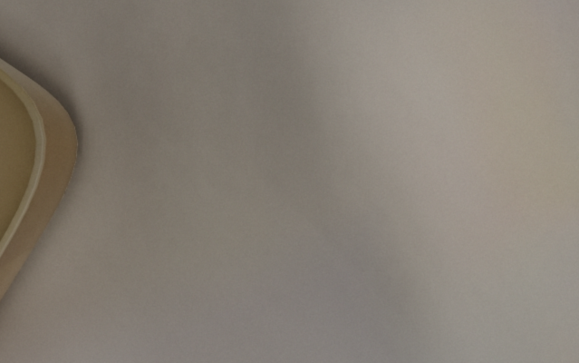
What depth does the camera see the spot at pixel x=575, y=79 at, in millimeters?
Roughly 245 millimeters
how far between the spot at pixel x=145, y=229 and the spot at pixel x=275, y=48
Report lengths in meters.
Roughly 0.094 meters
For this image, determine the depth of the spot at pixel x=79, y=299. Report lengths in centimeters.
Roughly 27.1 centimeters
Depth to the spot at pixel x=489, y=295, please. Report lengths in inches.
Roughly 10.0 inches
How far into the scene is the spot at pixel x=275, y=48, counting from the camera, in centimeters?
Roughly 25.5 centimeters
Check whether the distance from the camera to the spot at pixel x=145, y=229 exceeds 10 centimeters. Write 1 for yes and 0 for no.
1
